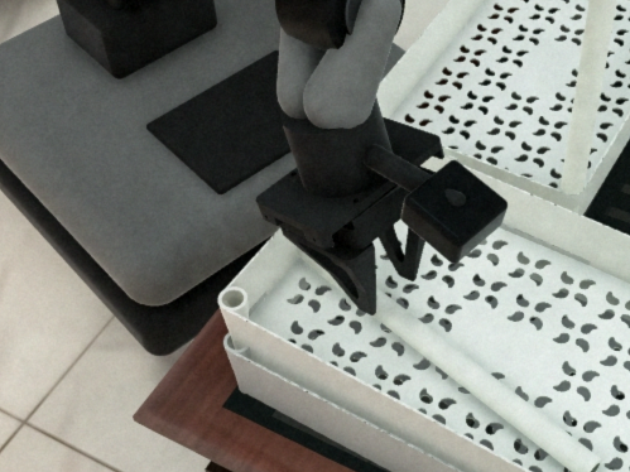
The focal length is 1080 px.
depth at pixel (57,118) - 130.9 cm
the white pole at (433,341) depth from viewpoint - 68.8 cm
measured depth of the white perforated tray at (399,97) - 90.2 cm
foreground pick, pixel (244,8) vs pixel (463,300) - pixel (463,300)
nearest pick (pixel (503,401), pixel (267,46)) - pixel (503,401)
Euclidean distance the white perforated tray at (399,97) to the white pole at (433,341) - 28.1 cm
